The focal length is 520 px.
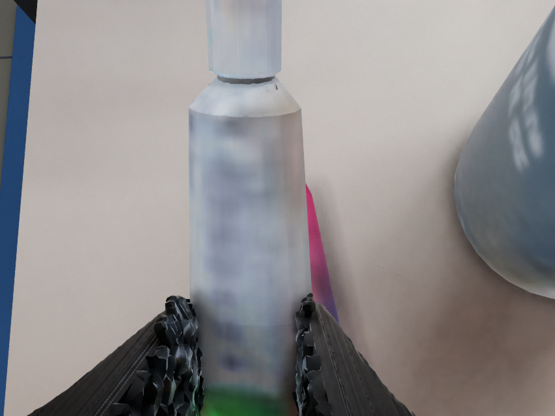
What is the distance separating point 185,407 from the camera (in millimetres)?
79

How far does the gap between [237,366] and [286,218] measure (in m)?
0.03

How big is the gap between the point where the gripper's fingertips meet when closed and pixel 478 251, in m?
0.11

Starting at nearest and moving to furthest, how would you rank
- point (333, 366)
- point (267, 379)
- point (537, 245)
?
1. point (333, 366)
2. point (267, 379)
3. point (537, 245)

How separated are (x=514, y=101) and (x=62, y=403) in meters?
0.11

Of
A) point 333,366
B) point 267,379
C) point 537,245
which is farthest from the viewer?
point 537,245

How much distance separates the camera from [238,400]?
92 millimetres

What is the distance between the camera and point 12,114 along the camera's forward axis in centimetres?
99.9

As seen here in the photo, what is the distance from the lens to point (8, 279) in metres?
0.93

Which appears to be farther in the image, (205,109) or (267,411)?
(267,411)

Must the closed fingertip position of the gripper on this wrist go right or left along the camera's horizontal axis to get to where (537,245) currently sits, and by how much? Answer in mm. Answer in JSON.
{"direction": "right", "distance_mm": 73}

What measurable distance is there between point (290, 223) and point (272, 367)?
27 millimetres

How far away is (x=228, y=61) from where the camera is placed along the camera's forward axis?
66 mm

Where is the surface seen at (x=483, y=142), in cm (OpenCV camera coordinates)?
(5.9, -1.9, 14.8)

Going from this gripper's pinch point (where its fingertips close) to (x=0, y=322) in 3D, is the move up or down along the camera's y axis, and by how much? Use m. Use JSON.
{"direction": "down", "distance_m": 0.179}

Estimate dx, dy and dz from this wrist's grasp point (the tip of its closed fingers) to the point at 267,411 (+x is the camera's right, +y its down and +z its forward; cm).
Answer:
(0.3, 1.5, 0.0)

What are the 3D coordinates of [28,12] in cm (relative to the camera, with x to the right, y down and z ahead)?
(-19.7, -15.5, 41.4)

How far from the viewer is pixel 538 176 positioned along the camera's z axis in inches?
4.50

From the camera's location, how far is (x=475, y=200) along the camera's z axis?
0.16 m

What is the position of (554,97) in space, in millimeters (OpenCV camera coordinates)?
(54, -22, 100)

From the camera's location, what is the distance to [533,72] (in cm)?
11.1

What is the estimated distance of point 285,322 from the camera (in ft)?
0.27

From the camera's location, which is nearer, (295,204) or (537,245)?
(295,204)

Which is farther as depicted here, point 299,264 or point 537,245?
point 537,245
